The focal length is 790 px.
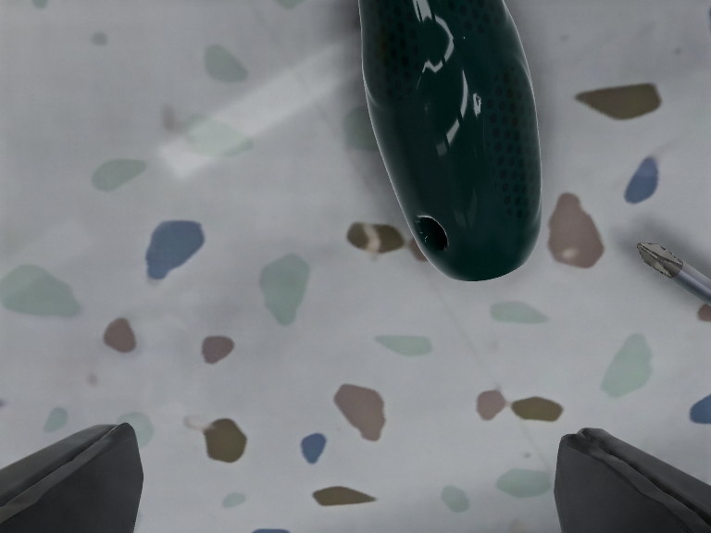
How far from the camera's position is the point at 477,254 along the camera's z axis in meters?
0.152

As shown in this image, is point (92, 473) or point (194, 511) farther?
point (194, 511)

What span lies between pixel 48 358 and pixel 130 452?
11.4 cm

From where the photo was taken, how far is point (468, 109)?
0.137m

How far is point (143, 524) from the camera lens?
234mm

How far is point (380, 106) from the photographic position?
0.477 feet

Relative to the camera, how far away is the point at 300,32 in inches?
6.34

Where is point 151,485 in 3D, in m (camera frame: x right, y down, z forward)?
(-0.058, 0.063, 0.226)

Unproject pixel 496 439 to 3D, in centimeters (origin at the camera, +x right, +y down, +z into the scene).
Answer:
(3.8, 4.7, 21.4)

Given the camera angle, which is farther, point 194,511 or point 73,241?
point 194,511

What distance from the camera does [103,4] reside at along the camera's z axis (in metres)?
0.159

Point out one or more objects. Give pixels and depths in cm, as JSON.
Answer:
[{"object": "green screwdriver", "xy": [451, 162], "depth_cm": 14.2}]

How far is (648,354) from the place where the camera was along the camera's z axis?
199 millimetres

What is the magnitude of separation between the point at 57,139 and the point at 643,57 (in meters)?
0.126

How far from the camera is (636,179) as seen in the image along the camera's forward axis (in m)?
0.175

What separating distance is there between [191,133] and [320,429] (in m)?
0.088

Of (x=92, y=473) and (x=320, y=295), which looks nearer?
(x=92, y=473)

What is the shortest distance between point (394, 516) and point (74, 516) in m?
0.160
